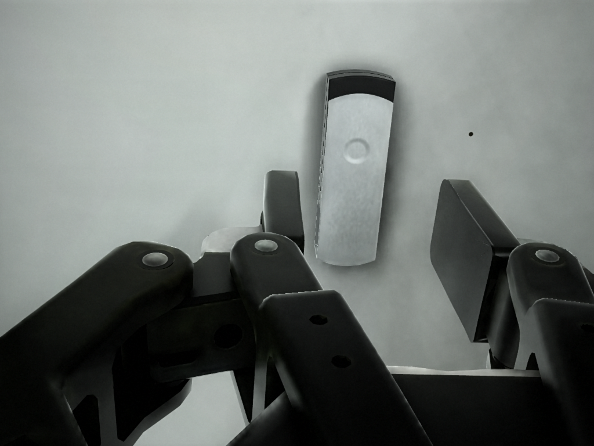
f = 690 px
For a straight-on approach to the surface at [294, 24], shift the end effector 15 millimetres left and 38 millimetres up.
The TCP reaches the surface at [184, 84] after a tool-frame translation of 44 millimetres left, 23 millimetres up and 33 millimetres forward.
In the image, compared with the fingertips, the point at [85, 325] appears lower.
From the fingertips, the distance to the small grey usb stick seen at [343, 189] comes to 23 millimetres.
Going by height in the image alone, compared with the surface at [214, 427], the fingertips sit higher.
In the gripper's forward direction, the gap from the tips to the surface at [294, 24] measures 33 millimetres.
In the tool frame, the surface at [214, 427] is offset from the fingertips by 42 millimetres left, 94 millimetres down and 32 millimetres forward.
